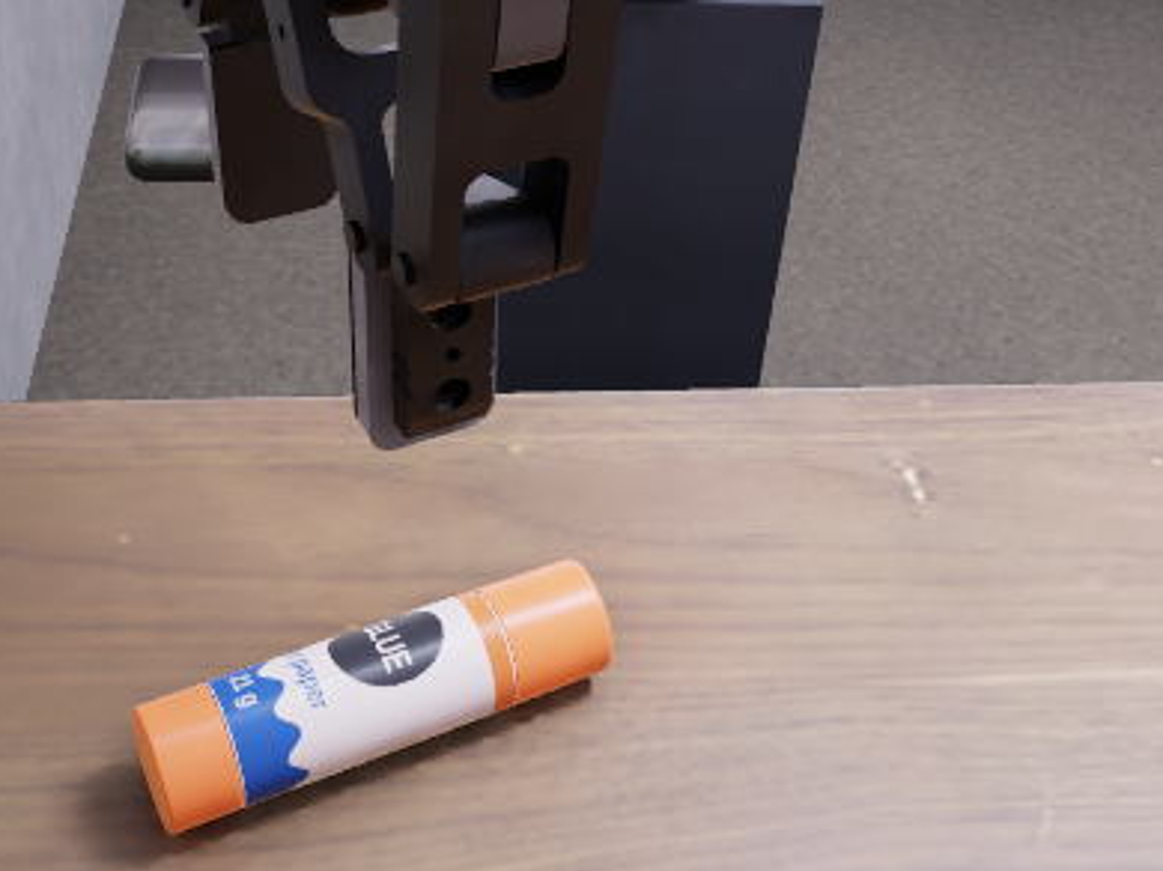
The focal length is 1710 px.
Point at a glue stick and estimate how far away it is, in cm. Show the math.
Location: (421, 681)
Edge pixels: (146, 773), (506, 640)
Size in the image = sqrt((506 - 146)^2 + (773 - 640)^2) = 384 px
True size: about 8.1 cm
Distance = focal length * true size / size in the image = 1710 * 8.1 / 384 = 36.1 cm
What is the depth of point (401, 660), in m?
0.373
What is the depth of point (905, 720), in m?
0.407
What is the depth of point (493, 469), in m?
0.460
